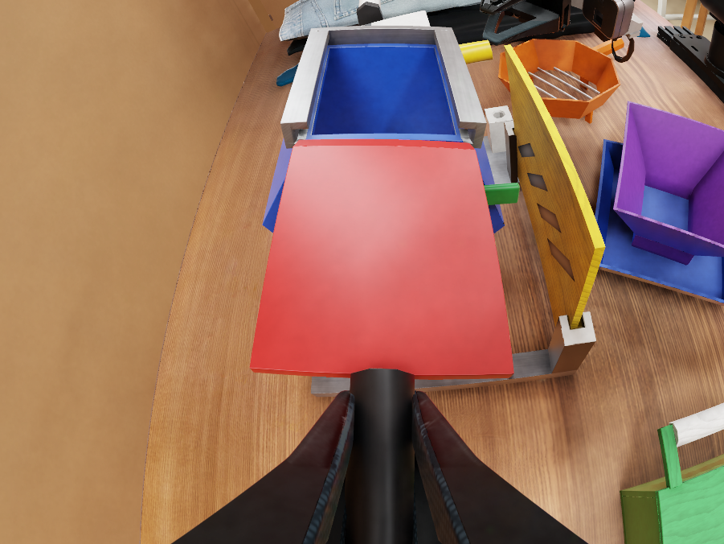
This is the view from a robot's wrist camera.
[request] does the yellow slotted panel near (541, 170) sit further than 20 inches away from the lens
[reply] no
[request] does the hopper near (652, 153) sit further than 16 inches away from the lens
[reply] no
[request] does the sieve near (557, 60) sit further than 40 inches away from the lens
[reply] no
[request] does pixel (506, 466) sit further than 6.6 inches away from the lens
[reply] yes
